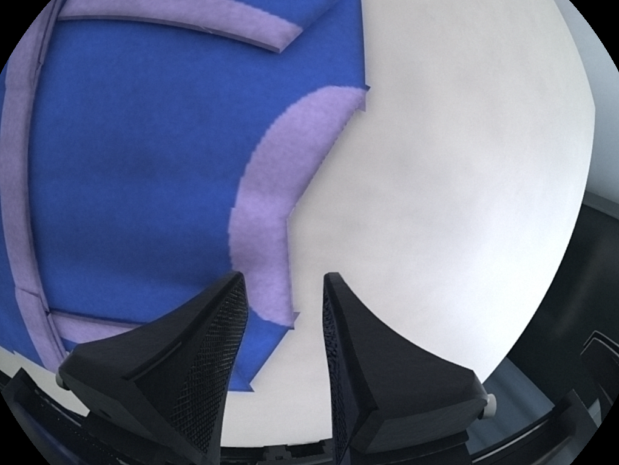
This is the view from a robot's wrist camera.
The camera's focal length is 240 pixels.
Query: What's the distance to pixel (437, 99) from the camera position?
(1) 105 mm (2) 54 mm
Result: 1
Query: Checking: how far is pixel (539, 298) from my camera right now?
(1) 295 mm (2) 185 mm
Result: 1
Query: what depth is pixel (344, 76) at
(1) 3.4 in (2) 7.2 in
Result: 1
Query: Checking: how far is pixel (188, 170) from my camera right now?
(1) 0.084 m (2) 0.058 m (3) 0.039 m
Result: 1
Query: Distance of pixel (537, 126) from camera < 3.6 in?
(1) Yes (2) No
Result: 2
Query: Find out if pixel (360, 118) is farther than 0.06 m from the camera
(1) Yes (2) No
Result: 1
